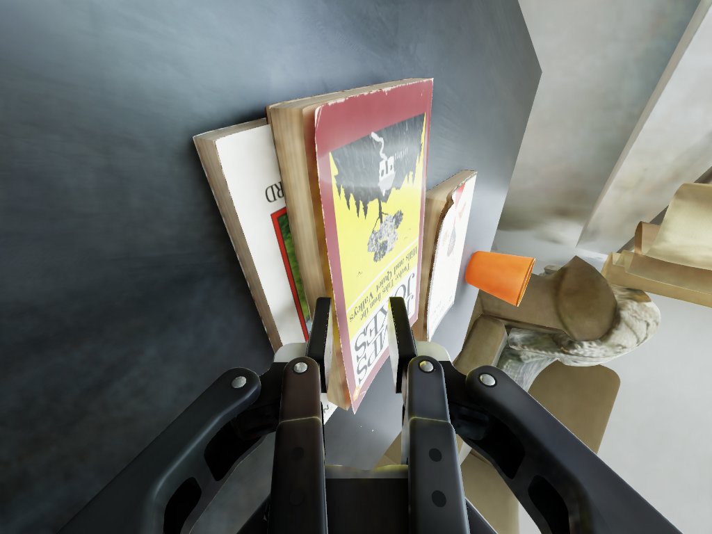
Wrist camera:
Prompt: What's the z-distance of the orange cup at pixel column 506, row 277 from the camera (centimeters)?
Response: From where the picture was taken, the orange cup at pixel column 506, row 277 is about 42.8cm away.

Prompt: Estimate depth: the book at pixel column 233, row 157. (Unit: centimeters)
Response: Along the camera's viewing axis, the book at pixel column 233, row 157 is 9.9cm out.

Prompt: The orange cup at pixel column 506, row 277 and the book at pixel column 233, row 157: distance (centimeters)?
Response: The actual distance between the orange cup at pixel column 506, row 277 and the book at pixel column 233, row 157 is close to 42.2cm.

